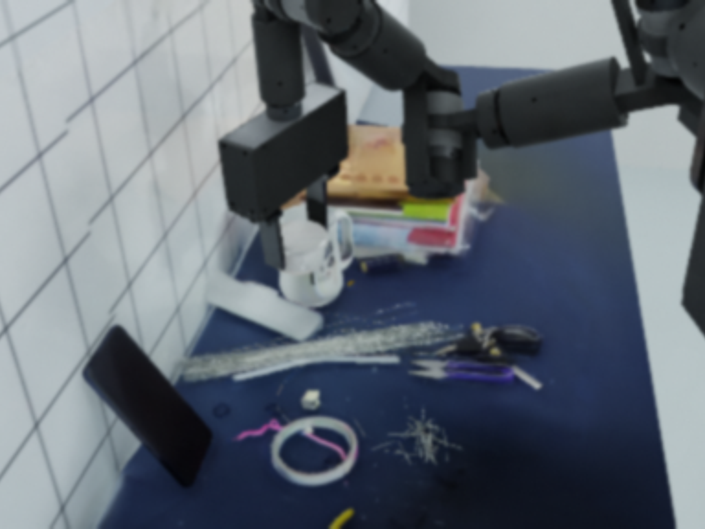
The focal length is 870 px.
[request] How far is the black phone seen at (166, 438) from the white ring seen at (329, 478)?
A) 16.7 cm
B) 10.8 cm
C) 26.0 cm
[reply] A
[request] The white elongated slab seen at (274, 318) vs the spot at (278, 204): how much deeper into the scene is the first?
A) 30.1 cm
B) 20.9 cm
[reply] B
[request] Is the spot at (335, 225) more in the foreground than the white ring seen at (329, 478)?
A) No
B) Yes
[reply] A
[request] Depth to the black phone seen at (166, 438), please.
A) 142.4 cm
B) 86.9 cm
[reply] B
